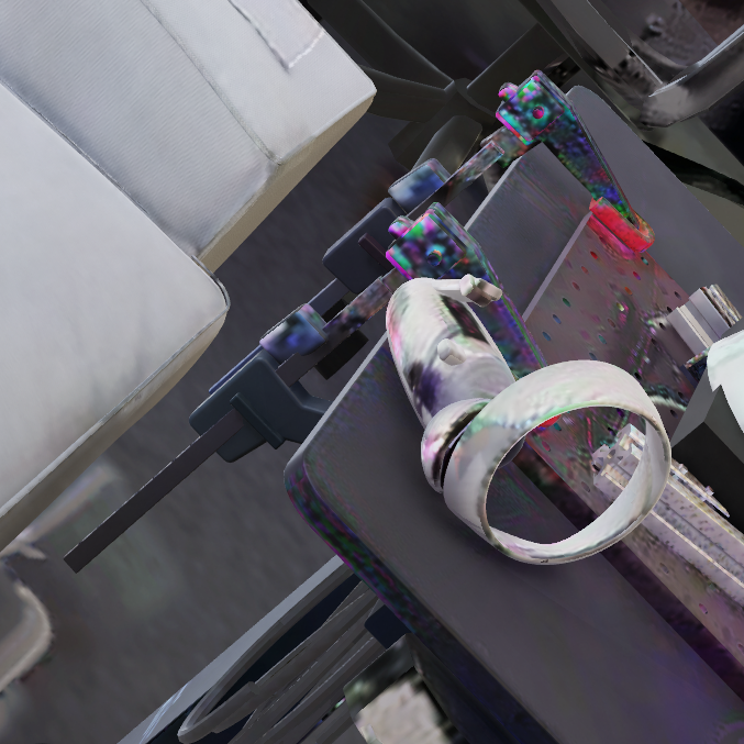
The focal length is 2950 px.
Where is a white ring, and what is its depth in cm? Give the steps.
Pixel: (488, 436)
Edge pixels: (390, 348), (646, 516)
Apparent span = √((646 − 390)² + (516 − 348)²) = 306 px
Real span ≈ 13.1 cm
Depth = focal length × real span ÷ apparent span = 2950 × 13.1 ÷ 306 = 126.3 cm
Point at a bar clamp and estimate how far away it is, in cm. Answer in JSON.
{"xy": [520, 117], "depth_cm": 152.6}
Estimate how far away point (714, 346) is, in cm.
141.3
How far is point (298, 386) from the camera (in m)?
1.357
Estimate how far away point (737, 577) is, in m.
1.350
